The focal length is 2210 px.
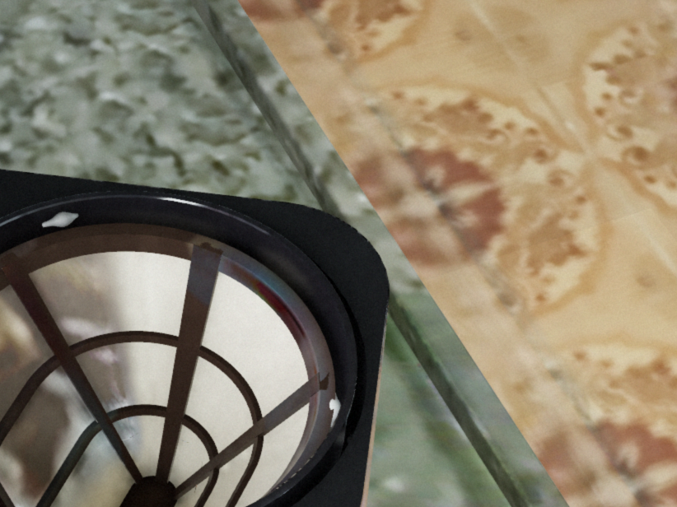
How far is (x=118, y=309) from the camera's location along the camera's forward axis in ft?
2.25

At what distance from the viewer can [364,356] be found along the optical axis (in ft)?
2.12

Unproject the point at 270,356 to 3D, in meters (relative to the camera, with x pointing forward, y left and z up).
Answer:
(0.672, 0.021, -0.031)

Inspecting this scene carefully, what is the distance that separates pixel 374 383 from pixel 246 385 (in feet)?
0.20

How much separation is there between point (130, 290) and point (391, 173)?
174.3 centimetres

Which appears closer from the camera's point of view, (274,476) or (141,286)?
(274,476)

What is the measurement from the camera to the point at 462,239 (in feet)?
7.73

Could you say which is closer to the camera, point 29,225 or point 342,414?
point 342,414

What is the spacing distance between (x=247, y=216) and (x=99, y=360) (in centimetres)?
6.8

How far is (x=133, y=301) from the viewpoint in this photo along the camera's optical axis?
68.6 centimetres

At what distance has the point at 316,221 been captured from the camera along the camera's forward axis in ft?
2.22

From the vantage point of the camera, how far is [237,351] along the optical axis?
0.68m

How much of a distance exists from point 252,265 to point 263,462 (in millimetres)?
60

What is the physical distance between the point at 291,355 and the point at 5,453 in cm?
9.1

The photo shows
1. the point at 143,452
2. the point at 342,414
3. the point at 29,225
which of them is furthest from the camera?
the point at 143,452

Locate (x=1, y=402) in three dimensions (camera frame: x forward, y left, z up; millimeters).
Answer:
(665, 101, -44)

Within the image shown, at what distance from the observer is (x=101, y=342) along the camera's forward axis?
0.69 meters

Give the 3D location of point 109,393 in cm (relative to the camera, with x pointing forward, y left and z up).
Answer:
(70.0, 7.2, -4.4)

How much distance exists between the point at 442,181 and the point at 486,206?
5.9 cm

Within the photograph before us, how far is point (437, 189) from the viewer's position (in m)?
2.41

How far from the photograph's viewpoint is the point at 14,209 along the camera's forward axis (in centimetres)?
67.4

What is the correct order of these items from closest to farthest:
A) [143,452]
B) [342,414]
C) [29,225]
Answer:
[342,414] → [29,225] → [143,452]
